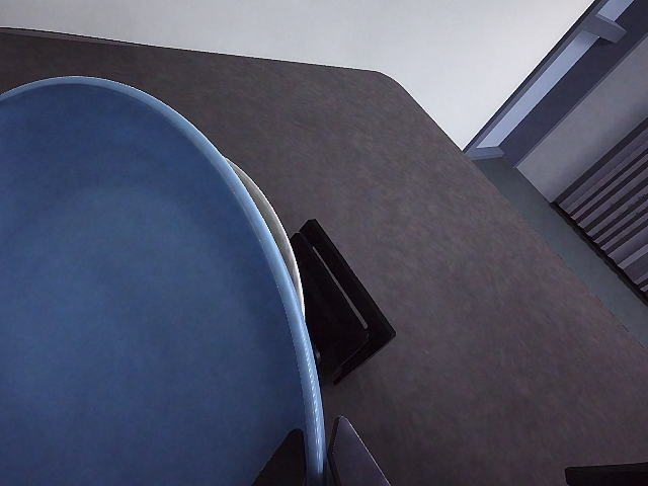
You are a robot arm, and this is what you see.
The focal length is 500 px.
camera proximity the spot at pixel (354, 155) vs the spot at pixel (164, 316)	spot at pixel (164, 316)
the spot at pixel (618, 356) depth estimate (cm)	70
estimated depth of the spot at pixel (399, 9) (cm)	85
estimated depth of the spot at pixel (50, 402) (cm)	15
